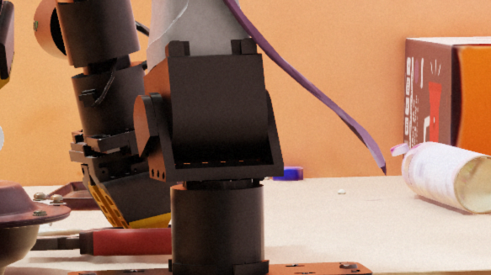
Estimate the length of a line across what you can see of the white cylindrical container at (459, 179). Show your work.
Real size ≈ 5.3 cm
Edges: (450, 206), (469, 150)
Size in pixels = √((469 − 450)² + (206 − 150)²) = 59 px
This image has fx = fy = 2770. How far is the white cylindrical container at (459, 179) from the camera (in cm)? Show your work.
Depth = focal length × real size ÷ size in pixels = 2770 × 5.3 ÷ 59 = 248.8 cm
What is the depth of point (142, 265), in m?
2.072
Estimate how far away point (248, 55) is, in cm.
183.8
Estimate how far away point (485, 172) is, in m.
2.394
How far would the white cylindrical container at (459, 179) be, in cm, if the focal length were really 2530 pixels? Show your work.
Depth = focal length × real size ÷ size in pixels = 2530 × 5.3 ÷ 59 = 227.3 cm
